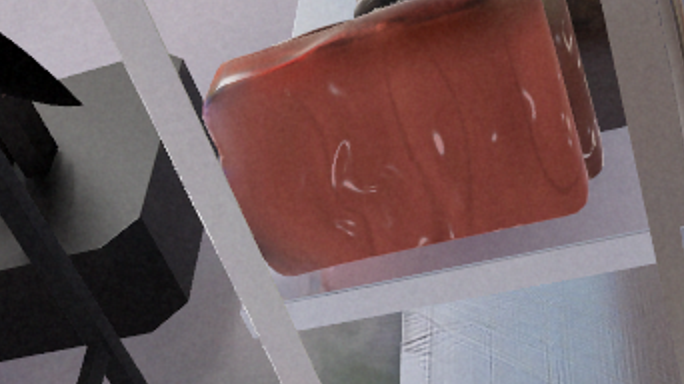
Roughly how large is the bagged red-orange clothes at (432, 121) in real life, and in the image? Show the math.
Real size ~ 29.8 cm
Opposite edges: (226, 176), (565, 86)
Size in the image = sqrt((565 - 226)**2 + (176 - 86)**2) = 351 px
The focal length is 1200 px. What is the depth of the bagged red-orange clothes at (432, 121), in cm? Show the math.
Depth = focal length * real size / size in the image = 1200 * 29.8 / 351 = 101.9 cm
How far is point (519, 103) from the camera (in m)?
0.999
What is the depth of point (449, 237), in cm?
111.2
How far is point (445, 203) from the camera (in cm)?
108.5
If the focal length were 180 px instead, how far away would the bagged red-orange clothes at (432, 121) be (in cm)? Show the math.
Depth = focal length * real size / size in the image = 180 * 29.8 / 351 = 15.3 cm
